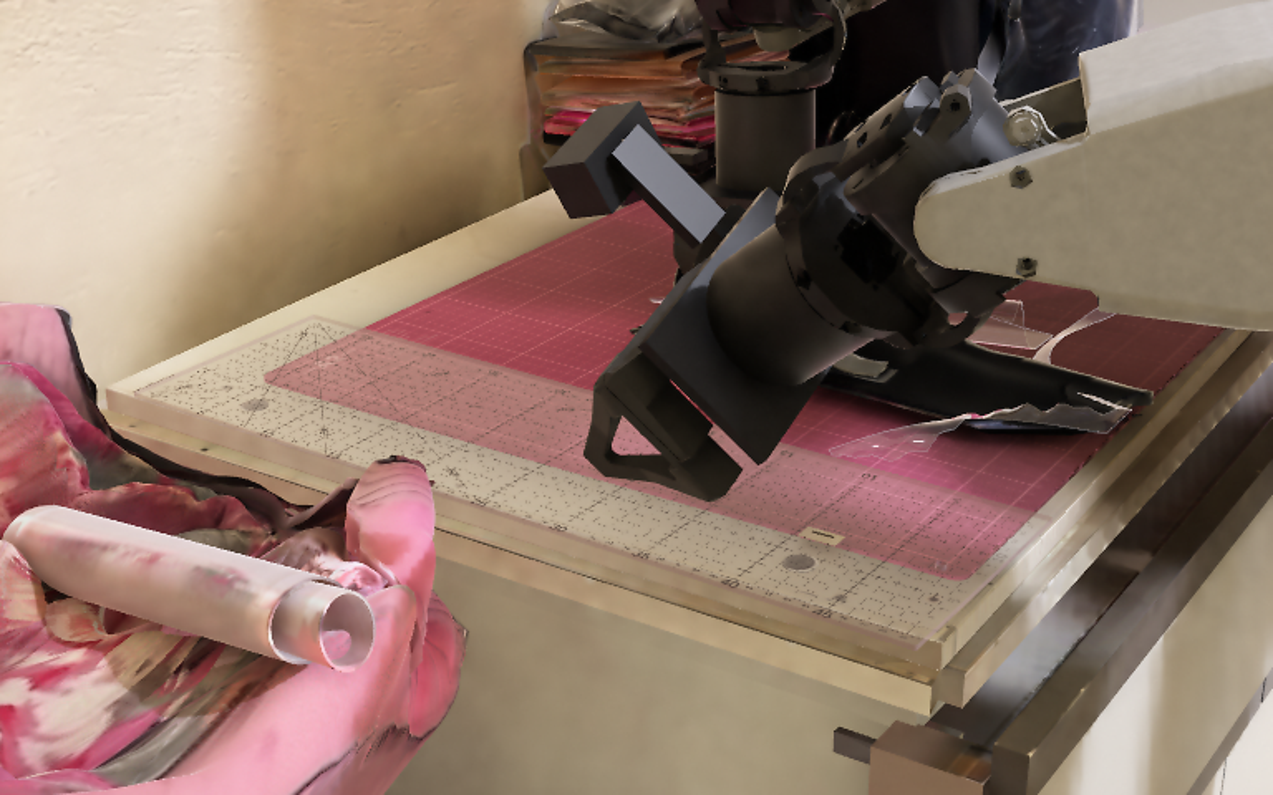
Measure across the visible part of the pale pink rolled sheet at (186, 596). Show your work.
True size ≈ 3.9 cm
Edge pixels: (178, 629), (201, 543)
Size in the image = √((201 - 178)² + (629 - 543)²) = 89 px
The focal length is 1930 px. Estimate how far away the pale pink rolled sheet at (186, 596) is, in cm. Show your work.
Distance from the camera = focal length · true size / size in the image = 1930 · 3.9 / 89 = 84.6 cm
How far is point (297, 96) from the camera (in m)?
1.30
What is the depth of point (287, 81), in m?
1.28
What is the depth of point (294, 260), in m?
1.33
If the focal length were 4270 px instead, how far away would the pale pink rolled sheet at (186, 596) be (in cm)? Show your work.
Distance from the camera = focal length · true size / size in the image = 4270 · 3.9 / 89 = 187.1 cm
